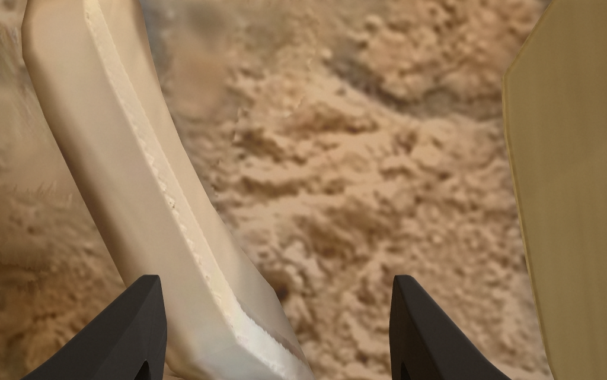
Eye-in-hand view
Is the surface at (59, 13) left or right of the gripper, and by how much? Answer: Approximately 5.4 centimetres to the left.
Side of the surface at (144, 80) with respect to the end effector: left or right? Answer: The answer is left.
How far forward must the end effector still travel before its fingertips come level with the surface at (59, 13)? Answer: Still 7.3 centimetres.
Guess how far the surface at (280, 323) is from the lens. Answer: That's 19.6 centimetres.
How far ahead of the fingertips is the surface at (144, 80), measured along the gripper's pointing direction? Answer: 7.2 centimetres or so.
